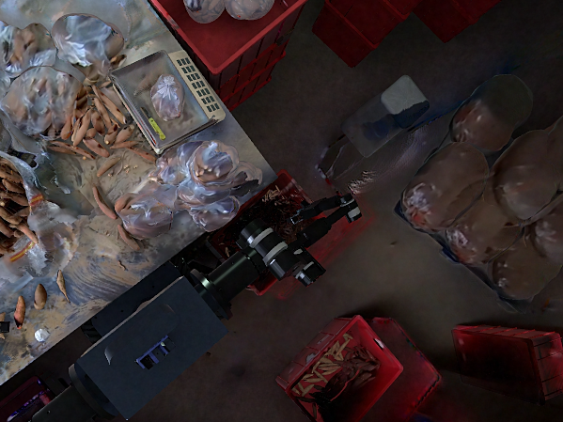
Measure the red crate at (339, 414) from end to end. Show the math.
Actual size ≈ 60.6 cm
Endpoints: (303, 414), (379, 337)
Size in the image = √((379 - 303)² + (414 - 337)²) = 108 px
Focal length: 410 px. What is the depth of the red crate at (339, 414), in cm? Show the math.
Depth = focal length · actual size / size in the image = 410 · 60.6 / 108 = 230.1 cm
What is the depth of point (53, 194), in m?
1.427
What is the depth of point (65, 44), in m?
1.497
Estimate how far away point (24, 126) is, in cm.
145.1
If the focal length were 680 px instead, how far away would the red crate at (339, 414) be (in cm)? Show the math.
Depth = focal length · actual size / size in the image = 680 · 60.6 / 108 = 381.6 cm
